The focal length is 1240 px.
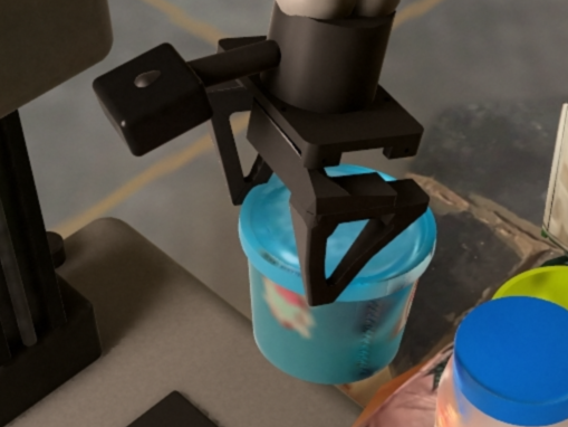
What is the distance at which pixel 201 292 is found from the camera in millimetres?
1401

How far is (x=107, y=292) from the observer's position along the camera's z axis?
4.601ft

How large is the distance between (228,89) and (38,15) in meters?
0.287

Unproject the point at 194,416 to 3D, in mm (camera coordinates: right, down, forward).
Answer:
(-91, 206, 1268)

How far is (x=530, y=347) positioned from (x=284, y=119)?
0.704 feet

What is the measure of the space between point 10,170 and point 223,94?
0.521 m

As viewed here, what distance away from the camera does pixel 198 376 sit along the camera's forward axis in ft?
4.308

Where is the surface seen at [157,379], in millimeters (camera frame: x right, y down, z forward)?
(-133, 175, 1312)

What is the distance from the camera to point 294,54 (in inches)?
22.23

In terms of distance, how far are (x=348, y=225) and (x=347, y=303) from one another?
0.152 feet

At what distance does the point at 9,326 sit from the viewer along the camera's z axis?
1.223 m

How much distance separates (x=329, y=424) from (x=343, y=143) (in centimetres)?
74.8

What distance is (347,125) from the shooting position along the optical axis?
0.570 metres

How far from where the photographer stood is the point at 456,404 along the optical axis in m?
0.695

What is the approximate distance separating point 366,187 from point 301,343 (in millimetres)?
123

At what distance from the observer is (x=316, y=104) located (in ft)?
1.881

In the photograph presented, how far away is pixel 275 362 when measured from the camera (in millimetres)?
685

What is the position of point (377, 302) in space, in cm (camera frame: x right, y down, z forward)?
(4.8, 4.5, 64.0)
